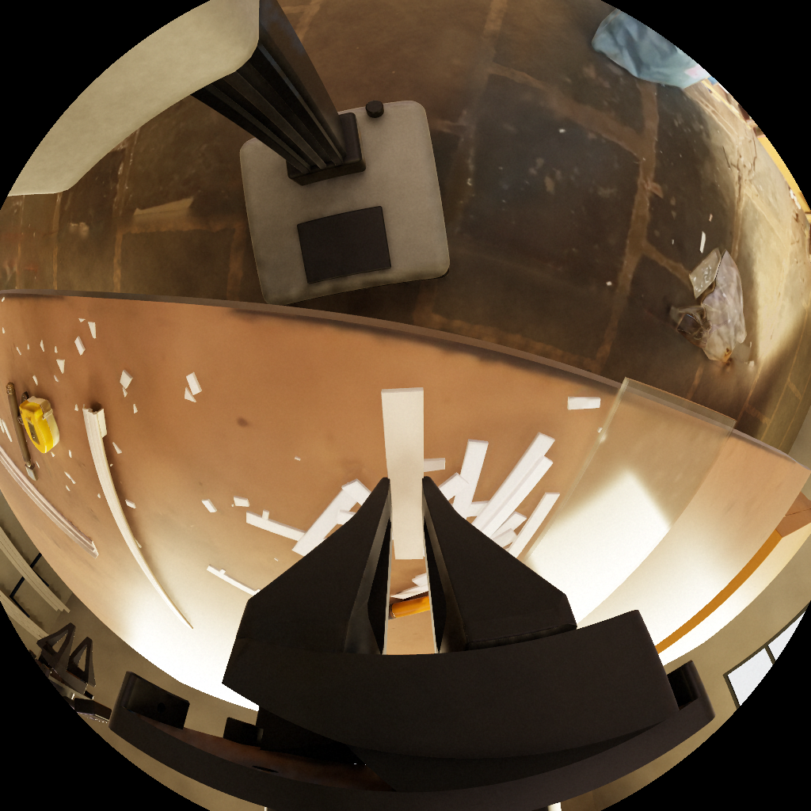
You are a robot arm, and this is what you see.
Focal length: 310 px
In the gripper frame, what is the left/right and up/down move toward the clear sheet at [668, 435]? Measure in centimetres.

right by 18.8 / down by 1.3

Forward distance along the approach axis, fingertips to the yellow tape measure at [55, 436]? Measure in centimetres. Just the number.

4.7

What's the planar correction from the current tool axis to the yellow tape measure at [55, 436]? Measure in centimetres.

left by 35.3 / down by 2.2

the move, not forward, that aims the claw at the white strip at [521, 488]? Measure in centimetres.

right by 7.1 / down by 4.4

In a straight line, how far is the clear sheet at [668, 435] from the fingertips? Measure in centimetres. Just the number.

19.4

